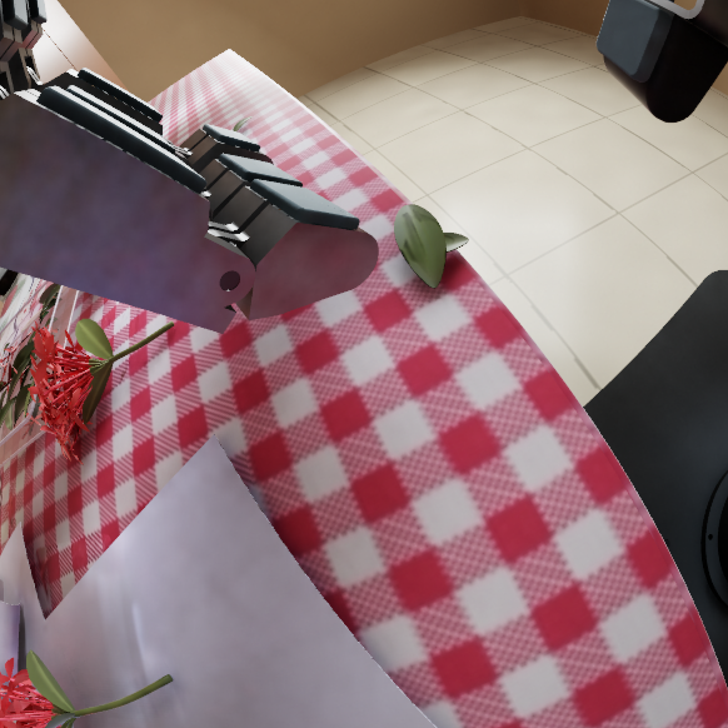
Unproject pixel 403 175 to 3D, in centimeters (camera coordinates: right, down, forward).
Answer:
(14.9, -69.6, 132.6)

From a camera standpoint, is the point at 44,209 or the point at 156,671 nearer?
the point at 44,209

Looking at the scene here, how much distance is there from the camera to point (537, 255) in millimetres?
979

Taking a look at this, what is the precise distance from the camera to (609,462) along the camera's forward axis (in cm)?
6.8

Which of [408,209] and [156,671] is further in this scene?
[408,209]

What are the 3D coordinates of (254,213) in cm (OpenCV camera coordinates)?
(-2.2, -3.1, 7.4)

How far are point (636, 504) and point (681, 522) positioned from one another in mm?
407

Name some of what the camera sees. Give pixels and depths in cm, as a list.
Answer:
- red flower sprig (94, 343): 13.0 cm
- green leaf (430, 255): 10.3 cm

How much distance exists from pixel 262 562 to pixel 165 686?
0.166ft

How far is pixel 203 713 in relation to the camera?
2.49 inches

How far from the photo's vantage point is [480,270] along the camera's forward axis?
1.02m

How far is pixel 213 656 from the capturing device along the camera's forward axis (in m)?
0.07

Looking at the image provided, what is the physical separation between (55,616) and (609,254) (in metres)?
1.20

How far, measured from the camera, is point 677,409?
359 millimetres

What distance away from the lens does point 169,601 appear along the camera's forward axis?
8.1 cm

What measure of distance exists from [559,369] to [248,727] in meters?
0.90

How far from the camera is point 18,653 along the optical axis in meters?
0.09
